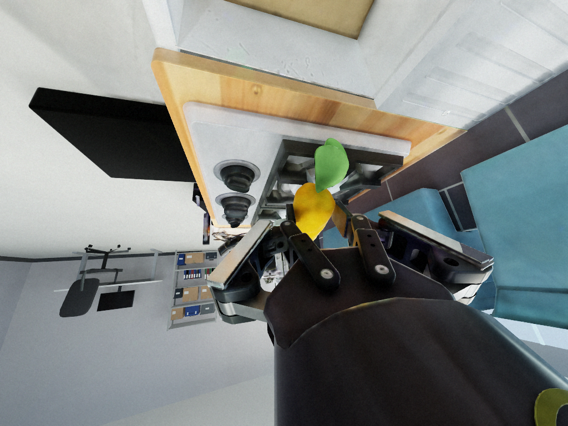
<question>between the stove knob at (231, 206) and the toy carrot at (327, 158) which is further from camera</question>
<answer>the stove knob</answer>
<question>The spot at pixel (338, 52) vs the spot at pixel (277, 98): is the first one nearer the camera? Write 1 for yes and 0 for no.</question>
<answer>0</answer>
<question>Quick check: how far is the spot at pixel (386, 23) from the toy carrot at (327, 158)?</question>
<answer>127 millimetres</answer>
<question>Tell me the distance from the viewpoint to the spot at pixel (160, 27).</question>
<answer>93 millimetres</answer>
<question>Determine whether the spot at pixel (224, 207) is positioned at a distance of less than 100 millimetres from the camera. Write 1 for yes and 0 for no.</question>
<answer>0</answer>
